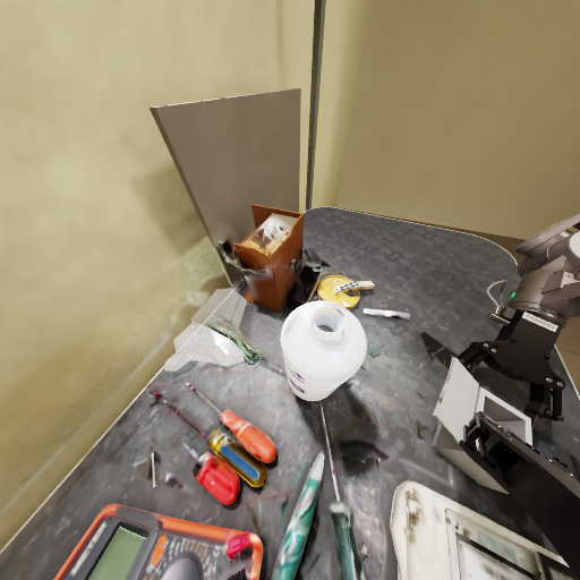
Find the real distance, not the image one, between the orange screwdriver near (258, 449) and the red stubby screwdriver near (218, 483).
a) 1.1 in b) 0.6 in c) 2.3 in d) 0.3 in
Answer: c)
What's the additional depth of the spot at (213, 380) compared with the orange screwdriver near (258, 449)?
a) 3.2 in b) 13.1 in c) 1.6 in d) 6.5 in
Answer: a)
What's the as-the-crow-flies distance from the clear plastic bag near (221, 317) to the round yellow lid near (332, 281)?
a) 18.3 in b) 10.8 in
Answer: b)
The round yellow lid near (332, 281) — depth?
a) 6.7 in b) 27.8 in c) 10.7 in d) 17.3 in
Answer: d)
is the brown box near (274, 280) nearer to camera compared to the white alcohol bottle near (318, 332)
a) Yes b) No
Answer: b)
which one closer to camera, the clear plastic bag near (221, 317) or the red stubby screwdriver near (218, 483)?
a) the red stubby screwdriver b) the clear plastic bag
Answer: a)
